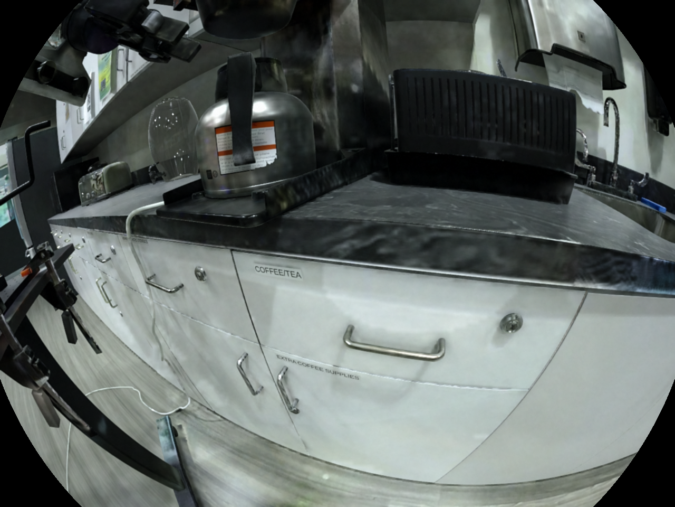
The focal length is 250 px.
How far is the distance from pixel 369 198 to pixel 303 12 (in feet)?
1.151

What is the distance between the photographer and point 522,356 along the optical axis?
8.21 inches

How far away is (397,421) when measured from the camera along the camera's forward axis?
1.096ft

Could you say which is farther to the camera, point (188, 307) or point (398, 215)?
point (188, 307)

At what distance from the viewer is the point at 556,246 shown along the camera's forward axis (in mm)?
146

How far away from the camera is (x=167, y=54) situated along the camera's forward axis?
14.0 centimetres

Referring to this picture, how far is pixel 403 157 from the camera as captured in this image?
0.303m

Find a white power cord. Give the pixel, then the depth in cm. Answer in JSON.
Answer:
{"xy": [130, 244], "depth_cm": 35.1}

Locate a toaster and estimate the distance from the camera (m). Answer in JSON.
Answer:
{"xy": [115, 175], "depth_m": 0.885}

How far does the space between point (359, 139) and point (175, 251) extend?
0.339 metres

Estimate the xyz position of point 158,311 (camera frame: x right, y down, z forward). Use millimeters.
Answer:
(-416, 135, 464)

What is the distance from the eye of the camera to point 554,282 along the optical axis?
0.158 metres

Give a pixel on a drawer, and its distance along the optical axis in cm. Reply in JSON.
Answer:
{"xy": [110, 256], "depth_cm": 48.5}

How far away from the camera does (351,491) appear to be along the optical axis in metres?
0.536

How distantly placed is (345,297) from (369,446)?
0.406m

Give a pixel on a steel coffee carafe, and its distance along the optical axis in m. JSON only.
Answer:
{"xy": [243, 129], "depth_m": 0.192}

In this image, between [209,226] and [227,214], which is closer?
[227,214]

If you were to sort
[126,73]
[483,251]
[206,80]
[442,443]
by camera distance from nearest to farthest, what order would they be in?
1. [483,251]
2. [442,443]
3. [126,73]
4. [206,80]

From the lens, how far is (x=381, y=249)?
0.204 meters

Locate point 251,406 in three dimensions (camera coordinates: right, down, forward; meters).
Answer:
(-0.215, 0.383, 0.514)

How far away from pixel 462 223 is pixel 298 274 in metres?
0.168

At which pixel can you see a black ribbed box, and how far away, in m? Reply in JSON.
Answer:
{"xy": [455, 127], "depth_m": 0.249}

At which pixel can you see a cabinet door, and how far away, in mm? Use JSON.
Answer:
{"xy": [413, 429], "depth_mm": 333}
